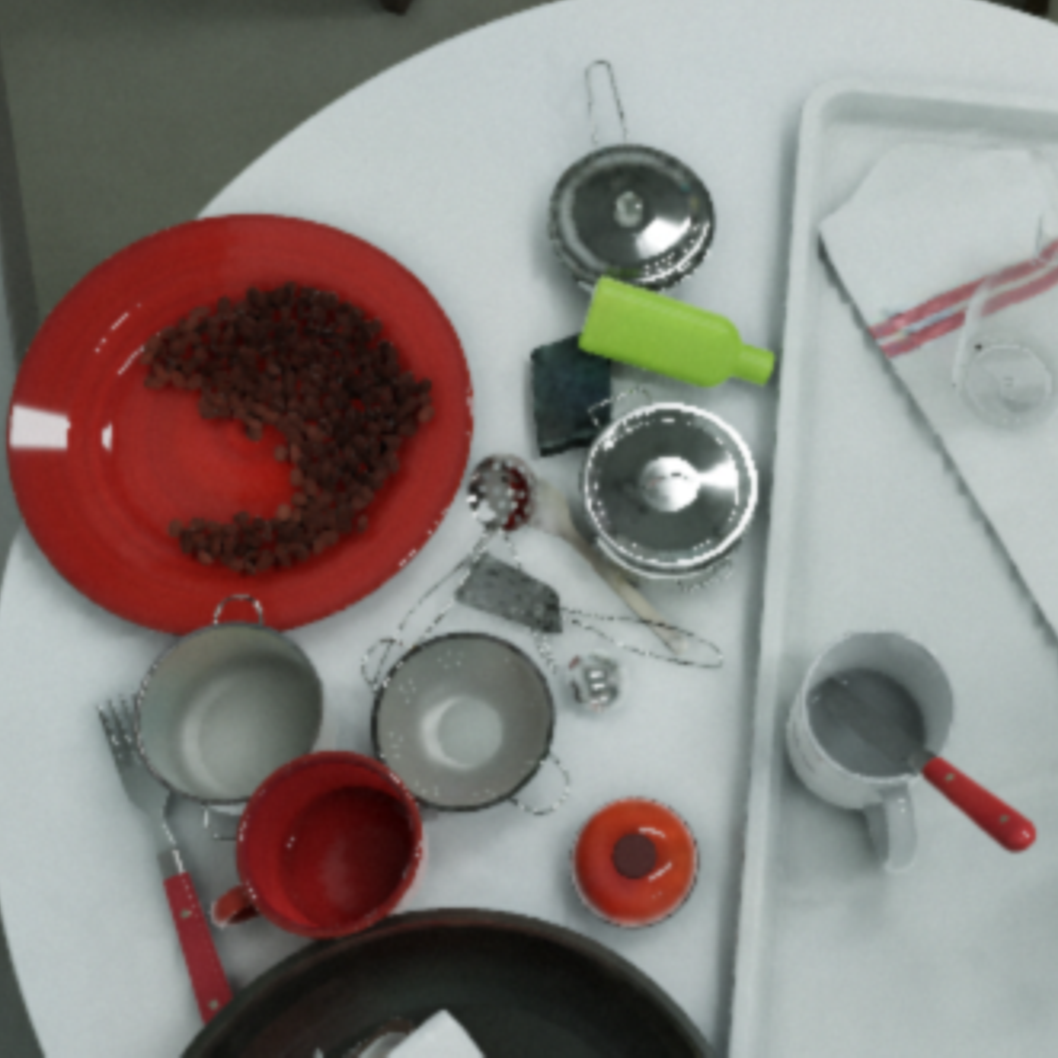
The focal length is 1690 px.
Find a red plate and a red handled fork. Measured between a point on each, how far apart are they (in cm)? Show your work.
Red plate: pixel (155, 449), depth ≈ 97.3 cm
Red handled fork: pixel (206, 963), depth ≈ 87.7 cm
Offset in the image plane ≈ 27.6 cm
Depth offset = 97.3 - 87.7 = 9.6 cm
Distance = √(offset in the image plane² + depth offset²) = √(27.6² + 9.6²) = 29.2 cm
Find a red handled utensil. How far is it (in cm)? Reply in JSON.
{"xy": [995, 819], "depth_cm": 77.4}
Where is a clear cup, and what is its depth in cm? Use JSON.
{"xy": [1056, 314], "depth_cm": 98.8}
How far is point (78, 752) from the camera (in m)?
0.918
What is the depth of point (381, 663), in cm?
94.3
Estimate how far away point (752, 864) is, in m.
0.894
